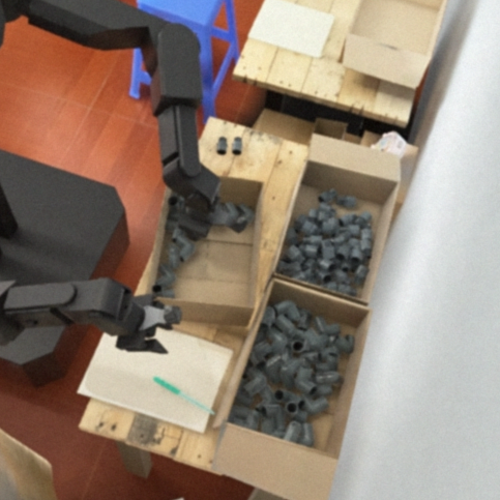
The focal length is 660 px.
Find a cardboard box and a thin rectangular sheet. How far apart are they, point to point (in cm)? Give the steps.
Cardboard box: at (251, 460), depth ≈ 119.3 cm
Thin rectangular sheet: at (290, 32), depth ≈ 186.9 cm
Difference in the image plane ≈ 102.0 cm
Depth difference = 186.9 − 119.3 = 67.6 cm
Straight-line distance = √(difference in the image plane² + depth difference²) = √(102.0² + 67.6²) = 122.4 cm
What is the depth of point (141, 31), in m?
1.34
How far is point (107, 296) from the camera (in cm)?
111.1
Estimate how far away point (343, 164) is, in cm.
153.5
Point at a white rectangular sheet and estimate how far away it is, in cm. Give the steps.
Location: (188, 371)
Opposite edges: (95, 351), (218, 391)
Apparent span = √((218 − 95)² + (391 − 351)²) = 129 px
Actual span ≈ 27.0 cm
Depth = focal length × actual span / apparent span = 660 × 27.0 / 129 = 138.1 cm
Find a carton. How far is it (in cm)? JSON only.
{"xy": [401, 4], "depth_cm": 195.7}
